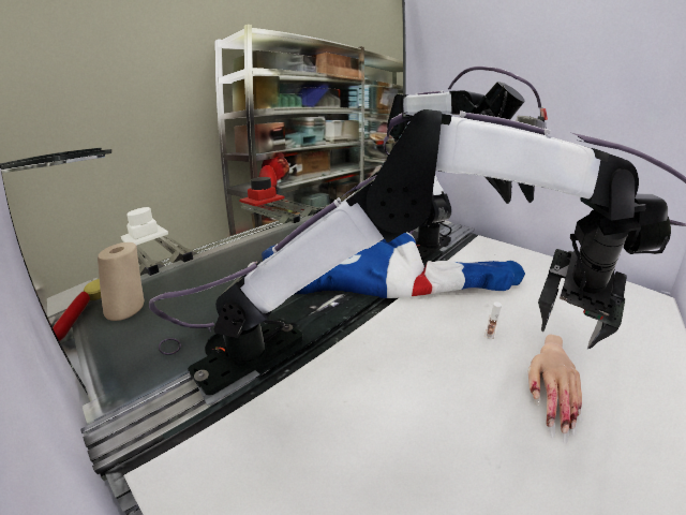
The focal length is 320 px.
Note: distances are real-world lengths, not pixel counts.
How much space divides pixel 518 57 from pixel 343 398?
3.442 ft

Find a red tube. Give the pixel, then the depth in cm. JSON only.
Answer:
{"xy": [73, 310], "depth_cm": 54.3}

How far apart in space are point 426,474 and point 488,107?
0.688 m

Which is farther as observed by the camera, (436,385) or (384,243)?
(384,243)

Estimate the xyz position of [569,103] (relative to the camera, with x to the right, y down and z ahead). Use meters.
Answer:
(0.679, -0.460, 0.715)

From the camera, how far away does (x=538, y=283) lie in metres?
0.709

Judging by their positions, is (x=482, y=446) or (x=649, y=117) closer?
(x=482, y=446)

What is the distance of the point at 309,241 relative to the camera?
14.21 inches

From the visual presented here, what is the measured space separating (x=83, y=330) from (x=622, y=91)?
4.963ft

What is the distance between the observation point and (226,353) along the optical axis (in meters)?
0.478

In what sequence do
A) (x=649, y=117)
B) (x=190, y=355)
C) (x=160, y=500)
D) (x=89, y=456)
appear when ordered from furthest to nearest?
(x=649, y=117) > (x=190, y=355) > (x=89, y=456) > (x=160, y=500)

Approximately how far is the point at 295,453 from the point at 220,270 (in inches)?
22.03

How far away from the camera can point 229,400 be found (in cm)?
43.3

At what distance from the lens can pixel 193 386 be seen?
43.9 centimetres

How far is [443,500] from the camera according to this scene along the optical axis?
27.5 centimetres

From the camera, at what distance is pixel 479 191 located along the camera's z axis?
1.029 metres

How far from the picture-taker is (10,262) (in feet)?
0.934

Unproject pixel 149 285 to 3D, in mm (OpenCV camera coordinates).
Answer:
(-494, 73, 715)
